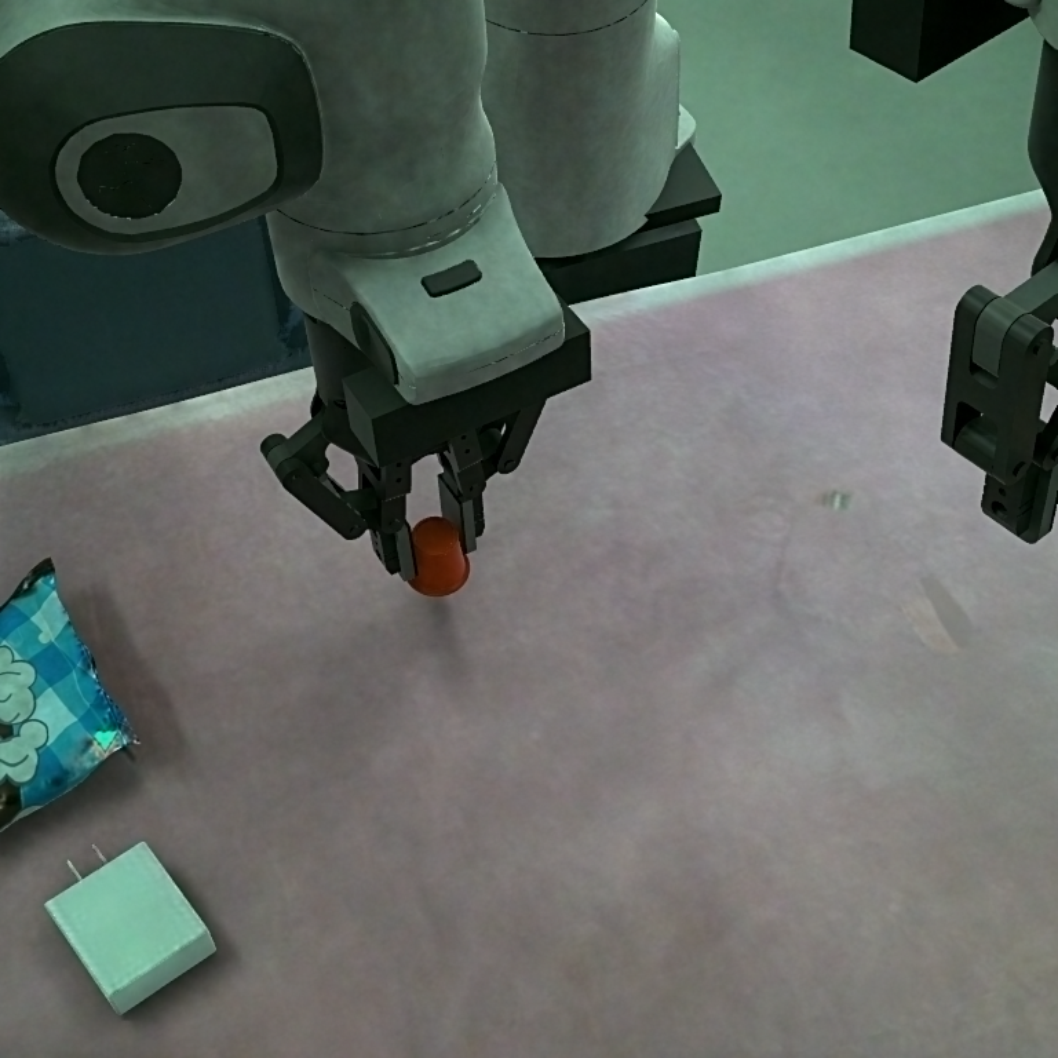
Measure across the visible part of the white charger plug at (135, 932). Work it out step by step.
Actual size ≈ 5.5 cm
Opposite edges: (95, 871), (169, 982)
Size in pixels = √((169 − 95)² + (982 − 871)²) = 133 px
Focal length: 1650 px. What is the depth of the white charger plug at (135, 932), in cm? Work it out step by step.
Distance from the camera = focal length × actual size / size in pixels = 1650 × 5.5 / 133 = 68.2 cm
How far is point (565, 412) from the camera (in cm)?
86.3
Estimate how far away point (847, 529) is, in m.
0.82
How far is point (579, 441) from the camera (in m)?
0.85
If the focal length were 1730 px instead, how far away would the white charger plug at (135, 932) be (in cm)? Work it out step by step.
Distance from the camera = focal length × actual size / size in pixels = 1730 × 5.5 / 133 = 71.5 cm
